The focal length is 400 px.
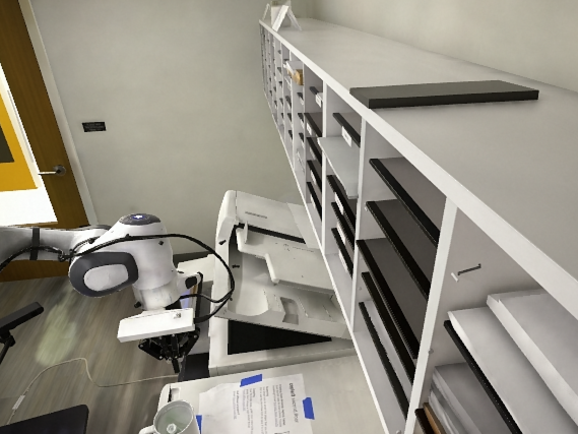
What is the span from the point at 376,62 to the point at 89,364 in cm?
246.7

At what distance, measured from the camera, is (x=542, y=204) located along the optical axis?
0.268 meters

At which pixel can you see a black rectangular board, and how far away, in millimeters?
(391,95), 512 millimeters

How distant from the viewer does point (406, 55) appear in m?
0.905

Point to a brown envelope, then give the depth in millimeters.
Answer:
[435, 421], 400 millimeters

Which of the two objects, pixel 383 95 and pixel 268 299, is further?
pixel 268 299

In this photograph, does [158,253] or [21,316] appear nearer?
[158,253]

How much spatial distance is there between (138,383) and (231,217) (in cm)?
156.5

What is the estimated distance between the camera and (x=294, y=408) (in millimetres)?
1029

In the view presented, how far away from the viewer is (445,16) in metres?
0.884

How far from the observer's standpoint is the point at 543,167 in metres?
0.324

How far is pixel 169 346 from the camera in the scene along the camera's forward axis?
852mm

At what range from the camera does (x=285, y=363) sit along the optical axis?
3.832ft

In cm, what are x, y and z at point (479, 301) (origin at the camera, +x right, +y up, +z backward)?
(17.6, -7.8, -36.4)

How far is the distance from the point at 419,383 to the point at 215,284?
2.532 feet

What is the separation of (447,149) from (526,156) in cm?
6.6

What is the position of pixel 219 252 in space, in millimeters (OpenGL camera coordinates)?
(-213, -110, -1248)

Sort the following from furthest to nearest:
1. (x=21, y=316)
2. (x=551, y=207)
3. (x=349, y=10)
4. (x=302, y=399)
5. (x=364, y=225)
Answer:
(x=349, y=10), (x=21, y=316), (x=302, y=399), (x=364, y=225), (x=551, y=207)

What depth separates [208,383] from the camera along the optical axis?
111.1 centimetres
